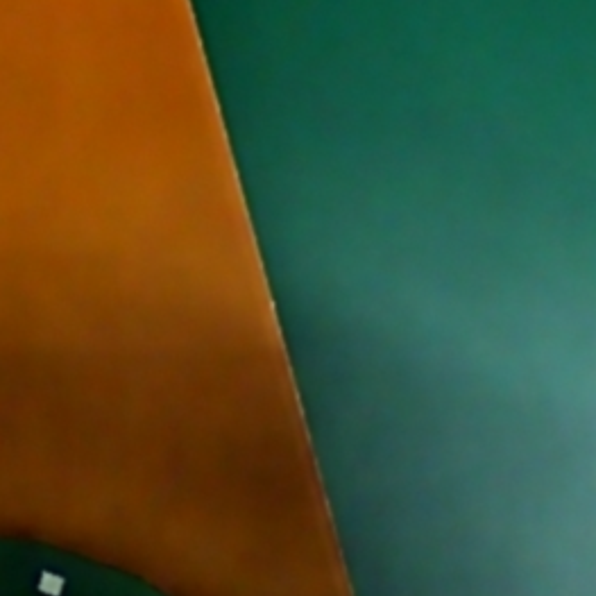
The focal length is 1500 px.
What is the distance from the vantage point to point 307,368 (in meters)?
0.189

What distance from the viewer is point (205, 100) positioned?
0.410 feet

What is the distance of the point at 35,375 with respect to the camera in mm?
125

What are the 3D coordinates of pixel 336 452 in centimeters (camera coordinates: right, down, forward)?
(0.5, 2.0, 18.9)

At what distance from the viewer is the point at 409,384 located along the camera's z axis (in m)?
0.189

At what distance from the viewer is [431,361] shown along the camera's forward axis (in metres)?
0.189

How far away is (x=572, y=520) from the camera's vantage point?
7.46 inches

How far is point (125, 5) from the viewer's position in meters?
0.125

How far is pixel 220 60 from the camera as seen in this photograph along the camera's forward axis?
0.619ft

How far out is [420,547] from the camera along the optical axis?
0.189 m

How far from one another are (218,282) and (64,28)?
25mm

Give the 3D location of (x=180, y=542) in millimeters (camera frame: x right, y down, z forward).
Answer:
(-10, 21, 125)

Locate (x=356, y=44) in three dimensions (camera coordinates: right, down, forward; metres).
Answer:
(0.007, -0.031, 0.189)
